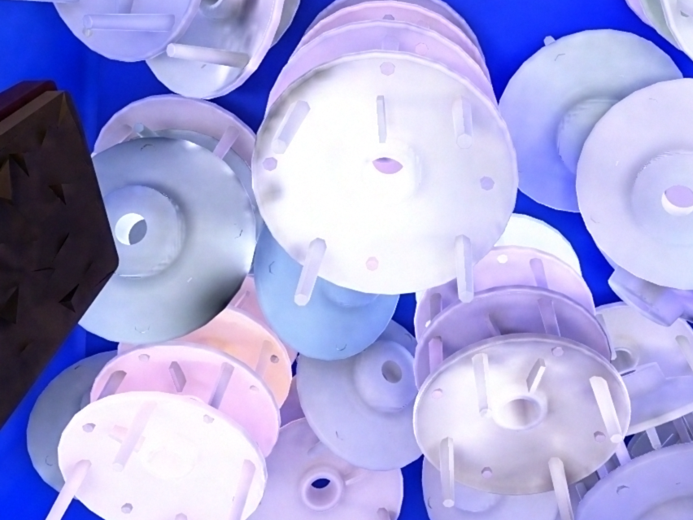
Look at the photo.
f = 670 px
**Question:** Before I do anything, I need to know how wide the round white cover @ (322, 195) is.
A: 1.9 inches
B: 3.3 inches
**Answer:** B

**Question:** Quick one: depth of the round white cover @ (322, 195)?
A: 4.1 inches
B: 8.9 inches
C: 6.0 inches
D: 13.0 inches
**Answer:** B

